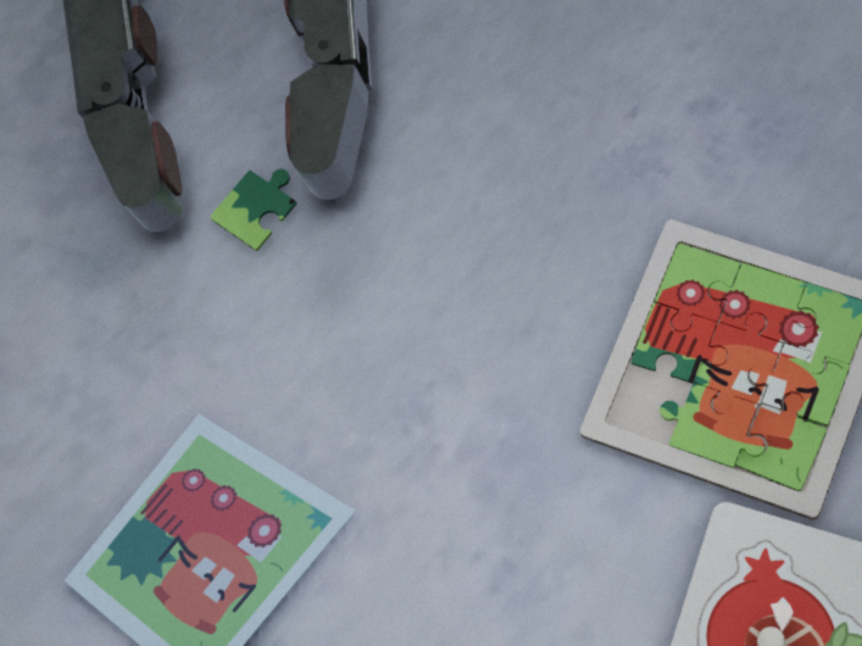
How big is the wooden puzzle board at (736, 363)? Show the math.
Actual size ≈ 10.7 cm
Edge pixels: (624, 323), (858, 407)
Size in the image = √((858 - 624)² + (407 - 323)²) = 249 px
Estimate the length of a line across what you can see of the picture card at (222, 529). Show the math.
Actual size ≈ 9.5 cm
Edge pixels: (134, 639), (277, 462)
Size in the image = √((277 - 134)² + (639 - 462)²) = 228 px
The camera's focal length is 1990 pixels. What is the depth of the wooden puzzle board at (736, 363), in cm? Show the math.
Depth = focal length · actual size / size in the image = 1990 · 10.7 / 249 = 85.5 cm
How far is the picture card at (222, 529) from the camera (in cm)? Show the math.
Depth = focal length · actual size / size in the image = 1990 · 9.5 / 228 = 82.9 cm
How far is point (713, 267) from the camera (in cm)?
88.0
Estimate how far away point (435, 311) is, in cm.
89.3
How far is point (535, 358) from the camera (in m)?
0.878
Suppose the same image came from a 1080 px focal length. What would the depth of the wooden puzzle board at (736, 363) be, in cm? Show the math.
Depth = focal length · actual size / size in the image = 1080 · 10.7 / 249 = 46.4 cm
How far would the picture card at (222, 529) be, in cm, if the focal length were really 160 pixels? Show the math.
Depth = focal length · actual size / size in the image = 160 · 9.5 / 228 = 6.7 cm
